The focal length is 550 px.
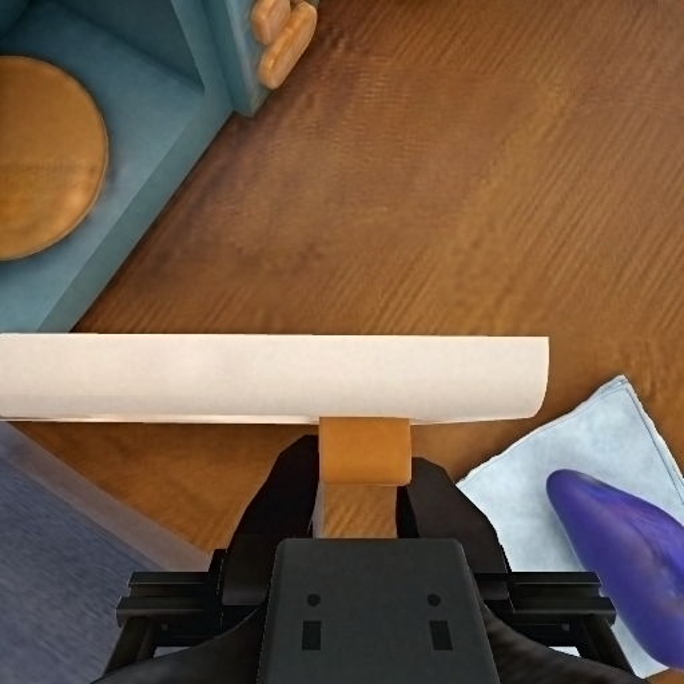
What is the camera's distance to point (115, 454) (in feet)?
0.76

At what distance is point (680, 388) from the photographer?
23.6 centimetres

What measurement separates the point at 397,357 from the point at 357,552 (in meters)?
0.03

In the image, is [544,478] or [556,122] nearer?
[544,478]

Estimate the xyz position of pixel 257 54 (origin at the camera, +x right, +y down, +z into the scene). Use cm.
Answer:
(-3.4, -11.4, 21.7)

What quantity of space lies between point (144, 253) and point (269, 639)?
20.8cm

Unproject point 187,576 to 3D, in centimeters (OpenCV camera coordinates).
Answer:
(-3.3, 5.0, 11.7)

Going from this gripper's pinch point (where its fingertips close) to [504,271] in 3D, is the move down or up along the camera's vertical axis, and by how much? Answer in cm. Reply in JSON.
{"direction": "up", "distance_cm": 7.2}

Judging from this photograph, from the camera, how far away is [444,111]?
0.26 m

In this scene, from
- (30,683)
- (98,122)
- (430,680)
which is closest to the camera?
(430,680)

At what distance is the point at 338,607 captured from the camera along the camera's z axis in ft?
0.24

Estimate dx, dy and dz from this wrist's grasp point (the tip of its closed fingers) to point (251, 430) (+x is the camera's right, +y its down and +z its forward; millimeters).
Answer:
(-44, -2, 78)

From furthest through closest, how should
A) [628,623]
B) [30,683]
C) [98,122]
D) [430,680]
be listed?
1. [30,683]
2. [98,122]
3. [628,623]
4. [430,680]

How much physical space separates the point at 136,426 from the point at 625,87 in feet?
0.90

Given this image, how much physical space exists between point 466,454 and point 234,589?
0.15 meters

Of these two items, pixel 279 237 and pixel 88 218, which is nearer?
pixel 88 218

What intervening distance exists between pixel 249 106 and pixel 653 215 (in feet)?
0.62

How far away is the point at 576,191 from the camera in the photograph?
25.0 cm

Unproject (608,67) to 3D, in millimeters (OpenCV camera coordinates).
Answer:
(127, -131, 260)

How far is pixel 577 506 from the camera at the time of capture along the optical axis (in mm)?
194

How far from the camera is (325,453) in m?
0.11

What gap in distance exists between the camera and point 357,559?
8.0 cm

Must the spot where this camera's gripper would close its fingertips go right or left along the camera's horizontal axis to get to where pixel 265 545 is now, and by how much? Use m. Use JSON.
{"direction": "left", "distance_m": 0.021}

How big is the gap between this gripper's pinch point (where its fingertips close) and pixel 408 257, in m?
0.12

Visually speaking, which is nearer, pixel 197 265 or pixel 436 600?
pixel 436 600

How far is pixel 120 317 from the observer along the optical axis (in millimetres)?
240

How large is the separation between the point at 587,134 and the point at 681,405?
0.13m
